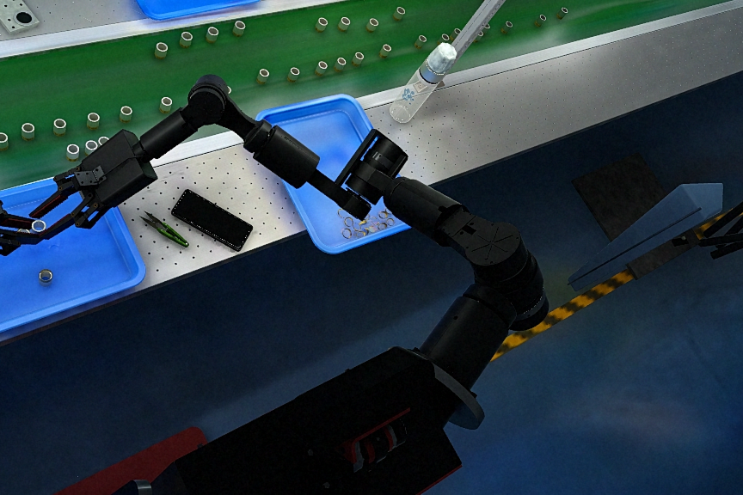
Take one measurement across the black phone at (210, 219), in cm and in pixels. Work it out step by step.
True size ~ 16.5 cm
Endpoints: (178, 200), (246, 240)
Apparent size = sqrt((246 - 178)**2 + (240 - 200)**2) = 79 px
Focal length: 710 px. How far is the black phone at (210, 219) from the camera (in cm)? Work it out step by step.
Distance from the camera = focal length * true size / apparent size = 710 * 16.5 / 79 = 148.3 cm
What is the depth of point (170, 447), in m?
1.952
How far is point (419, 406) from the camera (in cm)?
89.2
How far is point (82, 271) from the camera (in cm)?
136.3
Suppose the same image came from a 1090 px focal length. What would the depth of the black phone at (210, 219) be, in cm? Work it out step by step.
Distance from the camera = focal length * true size / apparent size = 1090 * 16.5 / 79 = 227.7 cm
